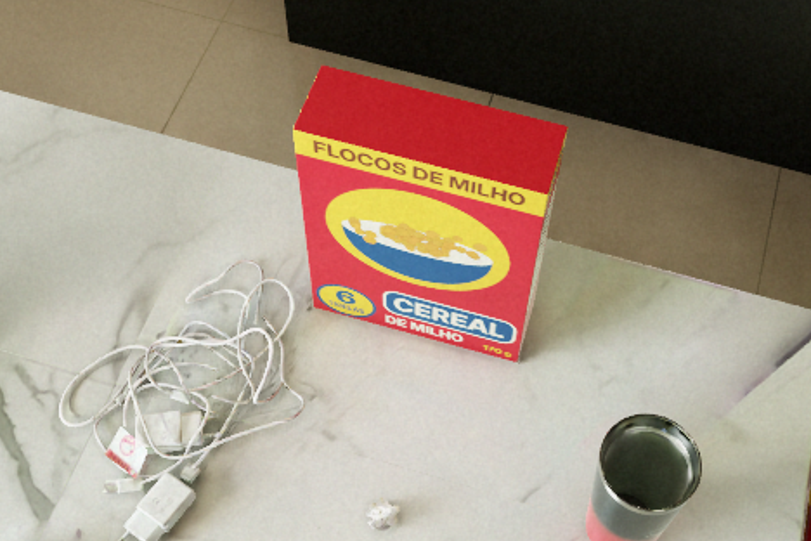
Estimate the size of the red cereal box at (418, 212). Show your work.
True size: about 22.0 cm
Edge pixels: (300, 183), (545, 245)
Size in the image = sqrt((545 - 300)^2 + (245 - 183)^2) = 253 px
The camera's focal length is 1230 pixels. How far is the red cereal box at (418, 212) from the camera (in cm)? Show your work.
Distance = focal length * true size / size in the image = 1230 * 22.0 / 253 = 107.0 cm
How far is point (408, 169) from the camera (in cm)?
100.8
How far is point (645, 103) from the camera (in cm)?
246.1
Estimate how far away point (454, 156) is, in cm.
100.0
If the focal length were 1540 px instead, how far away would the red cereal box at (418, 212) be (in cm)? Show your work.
Distance = focal length * true size / size in the image = 1540 * 22.0 / 253 = 133.9 cm
